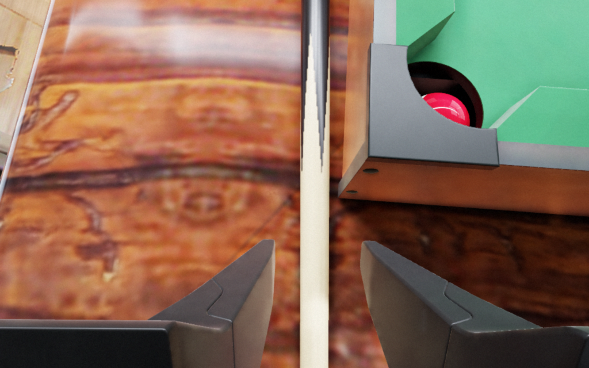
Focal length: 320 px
Give me the in-plane correction for aiming the gripper at point (507, 27). Say it as you would aloud. Answer: seventy-five millimetres right / seventy-seven millimetres up
For this image, determine the depth of the wooden cue stick at (311, 45). Say it as you would aloud. Answer: one hundred sixty-eight millimetres
How far to the side of the end effector does point (142, 204) lie? Say it as you would aloud. Answer: eighty-six millimetres left
Is the gripper going to be short of point (142, 204) even after moving 90 millimetres in the direction it points? (yes/no) Answer: no
Would a 57 millimetres advance of the TCP along its approach vector fall short of point (507, 27)? (yes/no) Answer: no
Please report the left/right offset of point (61, 264) from the gripper. Say it as you would aloud. Answer: one hundred twenty-two millimetres left
